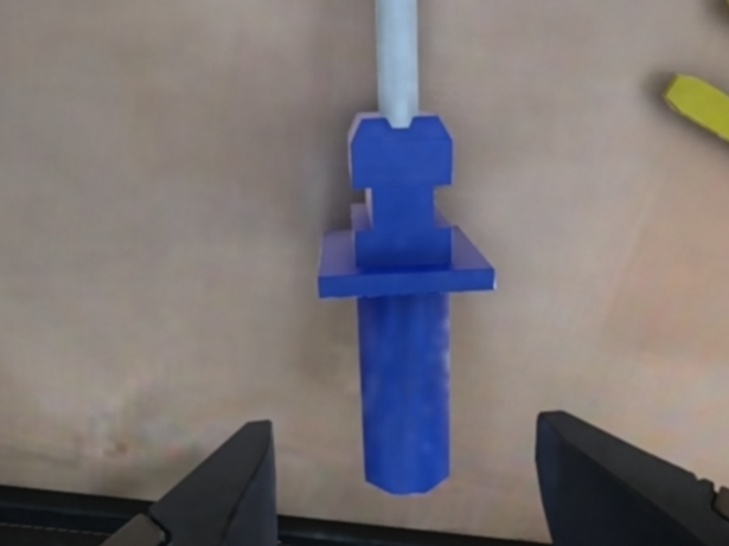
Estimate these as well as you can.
- the spot at pixel <286, 72> depth (from camera): 5.2 inches
- camera-to-spot at pixel <181, 475> distance: 7.0 inches
- range delta the spot at pixel <174, 399> minus the spot at pixel <549, 492>: 2.6 inches
- the spot at pixel <455, 467> or the spot at pixel <435, 262> farther away: the spot at pixel <455, 467>
- the spot at pixel <673, 333> depth value: 6.5 inches
- est. distance the spot at pixel <181, 475> to the spot at pixel <673, 333>: 5.2 inches
